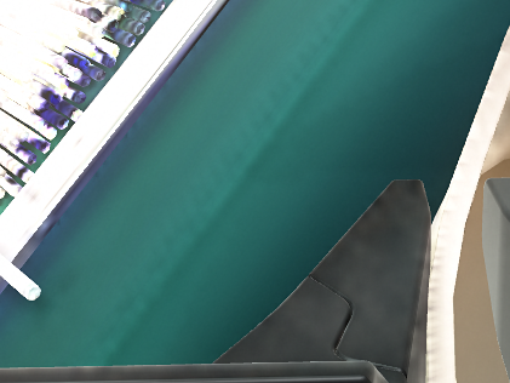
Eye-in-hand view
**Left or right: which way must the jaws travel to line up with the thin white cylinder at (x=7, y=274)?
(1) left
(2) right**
(1) left

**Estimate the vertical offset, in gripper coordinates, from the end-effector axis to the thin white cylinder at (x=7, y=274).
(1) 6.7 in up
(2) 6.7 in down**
(2) 6.7 in down

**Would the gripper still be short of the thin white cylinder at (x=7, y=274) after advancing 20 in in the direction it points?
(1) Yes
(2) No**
(2) No

